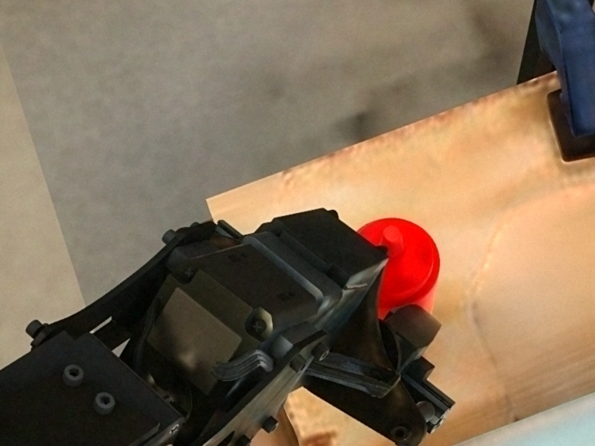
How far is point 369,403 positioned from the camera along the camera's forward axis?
373 millimetres

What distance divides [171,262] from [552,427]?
17.0cm

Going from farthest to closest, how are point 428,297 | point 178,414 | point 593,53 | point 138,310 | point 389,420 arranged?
point 593,53 > point 428,297 > point 389,420 > point 138,310 > point 178,414

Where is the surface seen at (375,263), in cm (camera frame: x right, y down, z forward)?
(2.3, 1.2, 35.6)

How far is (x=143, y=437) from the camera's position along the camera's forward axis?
265 mm

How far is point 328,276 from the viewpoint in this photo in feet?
1.115

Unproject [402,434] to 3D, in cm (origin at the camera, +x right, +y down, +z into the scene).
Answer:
(3.2, 6.4, 36.8)

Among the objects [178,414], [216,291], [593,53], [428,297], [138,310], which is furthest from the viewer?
[593,53]

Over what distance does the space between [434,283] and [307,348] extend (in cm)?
13.2

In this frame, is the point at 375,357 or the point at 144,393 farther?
the point at 375,357

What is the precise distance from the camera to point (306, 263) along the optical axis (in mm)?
336

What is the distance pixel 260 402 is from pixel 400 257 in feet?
0.428

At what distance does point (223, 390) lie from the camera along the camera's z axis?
30.1 cm

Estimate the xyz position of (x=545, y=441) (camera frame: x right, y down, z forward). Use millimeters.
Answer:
(84, 75, 416)

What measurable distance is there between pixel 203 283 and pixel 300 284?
0.037m

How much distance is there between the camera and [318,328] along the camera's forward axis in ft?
1.104

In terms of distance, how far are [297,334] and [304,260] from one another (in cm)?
3.5

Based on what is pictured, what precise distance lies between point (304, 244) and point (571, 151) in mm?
237

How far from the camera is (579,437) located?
415 mm

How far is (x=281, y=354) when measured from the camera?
0.303 metres

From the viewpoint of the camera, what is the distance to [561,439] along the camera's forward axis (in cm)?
41.6

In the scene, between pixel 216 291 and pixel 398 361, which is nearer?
pixel 216 291

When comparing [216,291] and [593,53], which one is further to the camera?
[593,53]
